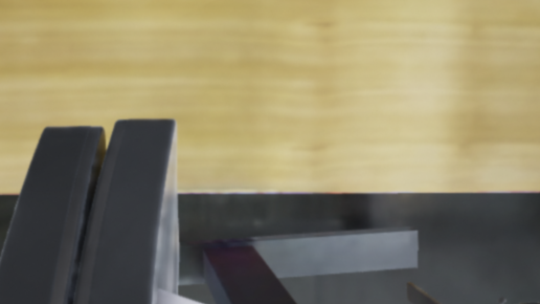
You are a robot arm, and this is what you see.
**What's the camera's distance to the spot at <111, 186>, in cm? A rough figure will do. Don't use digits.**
Eight centimetres

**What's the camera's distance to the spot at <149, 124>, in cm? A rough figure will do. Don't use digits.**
Nine centimetres

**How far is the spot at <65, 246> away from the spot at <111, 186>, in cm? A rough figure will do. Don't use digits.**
One centimetre

